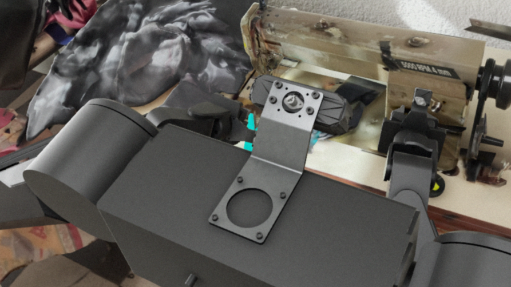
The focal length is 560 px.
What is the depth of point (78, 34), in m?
1.349
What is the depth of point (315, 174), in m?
0.493
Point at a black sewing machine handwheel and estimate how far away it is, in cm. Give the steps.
Location: (506, 84)
Edges: (496, 107), (508, 58)
Size in the image = sqrt((508 - 496)^2 + (107 - 58)^2) = 50 px
True size ≈ 8.7 cm
Distance from the camera = focal length * true size / size in the image = 560 * 8.7 / 50 = 97.4 cm
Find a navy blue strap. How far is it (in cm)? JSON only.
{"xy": [54, 34], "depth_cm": 147.3}
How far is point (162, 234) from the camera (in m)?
0.462
